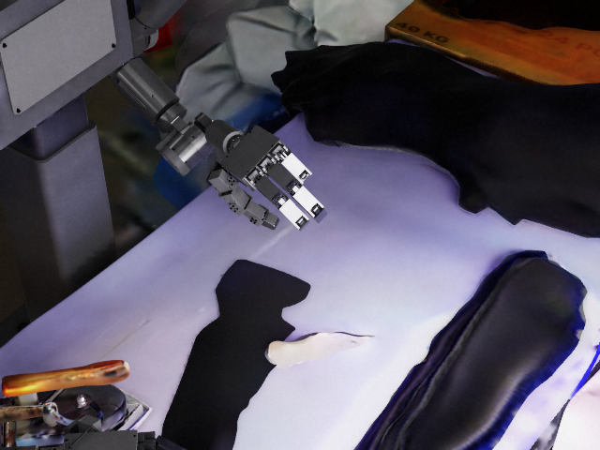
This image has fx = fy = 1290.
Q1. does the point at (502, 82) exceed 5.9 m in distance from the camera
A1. No.

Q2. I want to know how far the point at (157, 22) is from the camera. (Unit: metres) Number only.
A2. 2.39

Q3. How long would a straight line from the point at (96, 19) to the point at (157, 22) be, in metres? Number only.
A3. 0.33

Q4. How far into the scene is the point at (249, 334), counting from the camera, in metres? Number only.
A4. 2.14

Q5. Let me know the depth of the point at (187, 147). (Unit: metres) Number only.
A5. 2.36

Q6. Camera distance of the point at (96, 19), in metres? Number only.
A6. 2.06

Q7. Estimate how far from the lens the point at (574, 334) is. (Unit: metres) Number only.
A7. 2.11

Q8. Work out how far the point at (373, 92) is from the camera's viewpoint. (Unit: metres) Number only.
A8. 2.52

